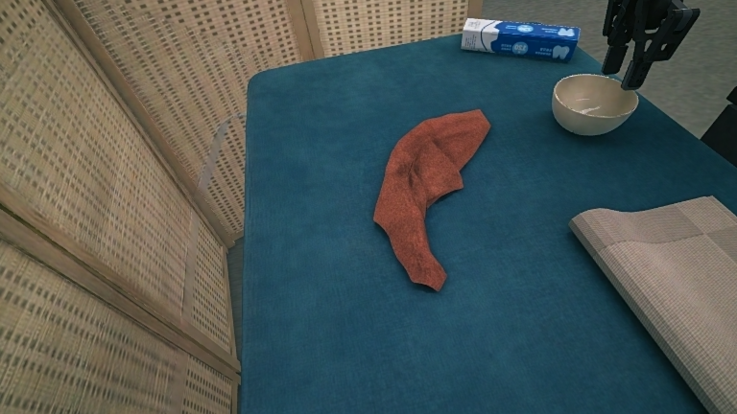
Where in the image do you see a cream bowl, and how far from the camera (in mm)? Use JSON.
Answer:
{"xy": [581, 104], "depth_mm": 604}

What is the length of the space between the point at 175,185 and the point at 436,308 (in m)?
0.94

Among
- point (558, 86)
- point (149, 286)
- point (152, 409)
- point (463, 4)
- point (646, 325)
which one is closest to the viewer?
point (646, 325)

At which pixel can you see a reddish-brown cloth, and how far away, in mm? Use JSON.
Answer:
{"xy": [429, 149], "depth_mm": 552}

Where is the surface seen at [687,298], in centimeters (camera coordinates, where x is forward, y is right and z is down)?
(36.2, 32.7, 9.4)

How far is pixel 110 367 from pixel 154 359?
11.9 cm

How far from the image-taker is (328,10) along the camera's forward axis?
98.0cm

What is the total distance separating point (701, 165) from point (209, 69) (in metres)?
1.05

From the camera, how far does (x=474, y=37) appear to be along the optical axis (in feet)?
2.46

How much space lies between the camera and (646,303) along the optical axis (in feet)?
1.18

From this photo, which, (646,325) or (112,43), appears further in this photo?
(112,43)

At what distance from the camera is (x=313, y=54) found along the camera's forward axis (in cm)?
107.1

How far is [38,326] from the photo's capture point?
457 millimetres

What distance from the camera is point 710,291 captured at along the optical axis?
387 millimetres

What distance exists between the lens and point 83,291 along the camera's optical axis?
54.0 centimetres

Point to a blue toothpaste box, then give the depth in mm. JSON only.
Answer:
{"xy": [529, 35], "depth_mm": 705}

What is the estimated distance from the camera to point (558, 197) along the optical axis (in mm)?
499

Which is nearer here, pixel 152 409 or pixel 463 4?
pixel 152 409

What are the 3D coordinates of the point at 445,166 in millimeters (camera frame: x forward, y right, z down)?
(536, 117, -62)

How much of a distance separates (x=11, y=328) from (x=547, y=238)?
2.194 feet
